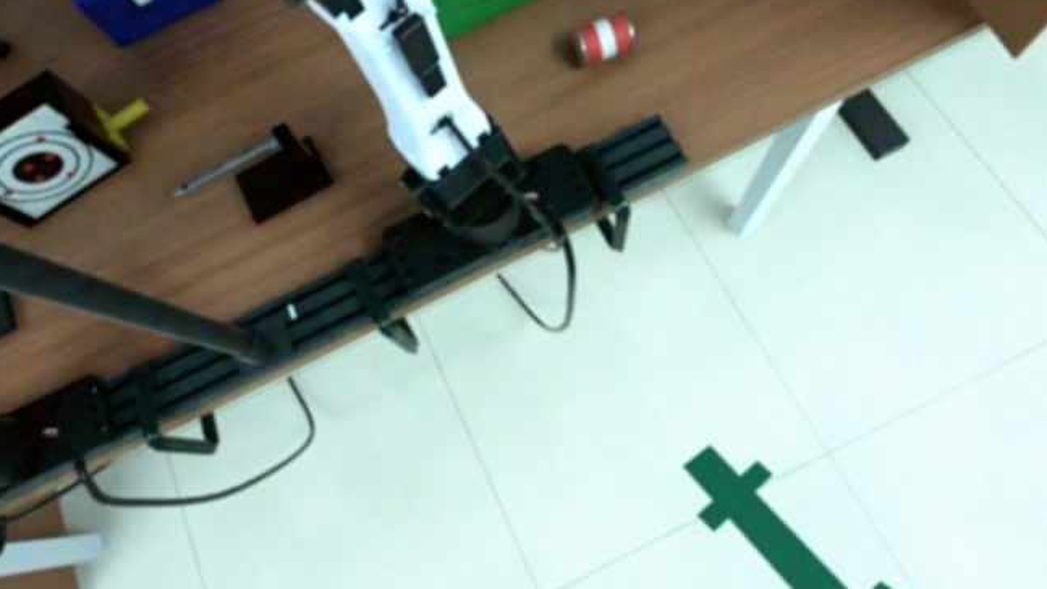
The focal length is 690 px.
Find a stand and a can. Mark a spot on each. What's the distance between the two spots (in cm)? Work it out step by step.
Stand: at (277, 186), depth ≈ 73.9 cm
Can: at (607, 33), depth ≈ 71.0 cm
Offset across the image ≈ 38.0 cm
Depth offset = 73.9 - 71.0 = 2.9 cm
Straight-line distance = √(offset across the image² + depth offset²) = √(38.0² + 2.9²) = 38.1 cm
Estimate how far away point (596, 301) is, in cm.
145.1
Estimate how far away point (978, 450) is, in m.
1.27
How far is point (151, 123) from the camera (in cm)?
79.8
